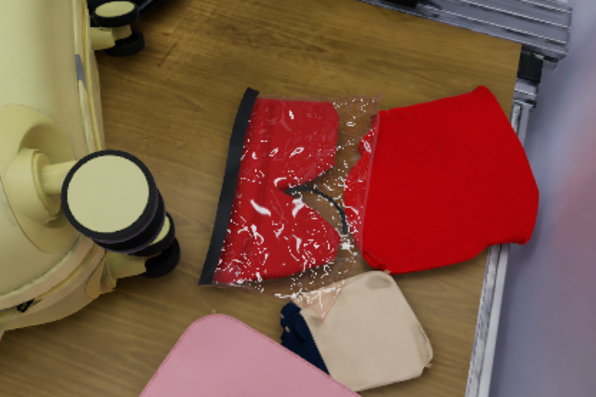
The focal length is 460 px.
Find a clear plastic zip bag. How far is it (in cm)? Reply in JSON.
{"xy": [317, 145], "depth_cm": 49.8}
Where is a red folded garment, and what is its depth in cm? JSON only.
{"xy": [464, 187], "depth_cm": 51.0}
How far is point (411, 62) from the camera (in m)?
0.592
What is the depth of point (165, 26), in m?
0.609
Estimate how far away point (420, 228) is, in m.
0.489
